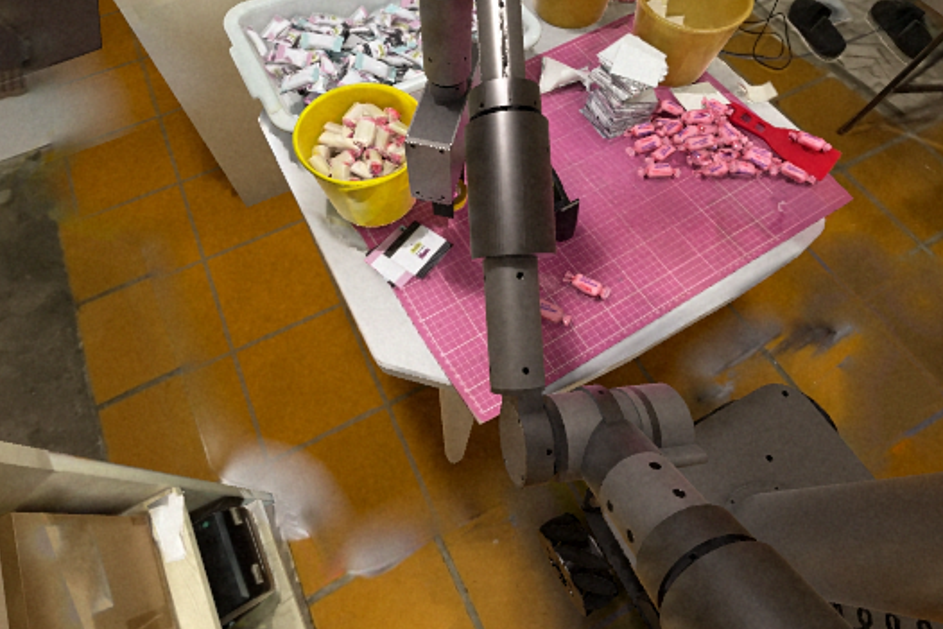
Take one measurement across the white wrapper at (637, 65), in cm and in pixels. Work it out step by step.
Real size ~ 6.8 cm
Endpoints: (615, 57), (661, 75)
Size in pixels = sqrt((661 - 615)**2 + (75 - 57)**2) = 49 px
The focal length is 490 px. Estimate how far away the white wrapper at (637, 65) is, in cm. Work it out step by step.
Depth = focal length * real size / size in pixels = 490 * 6.8 / 49 = 68.0 cm
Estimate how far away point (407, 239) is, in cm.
64.2
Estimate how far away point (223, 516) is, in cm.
92.8
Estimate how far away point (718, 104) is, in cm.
72.2
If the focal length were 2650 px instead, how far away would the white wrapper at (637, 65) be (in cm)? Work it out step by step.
Depth = focal length * real size / size in pixels = 2650 * 6.8 / 49 = 367.8 cm
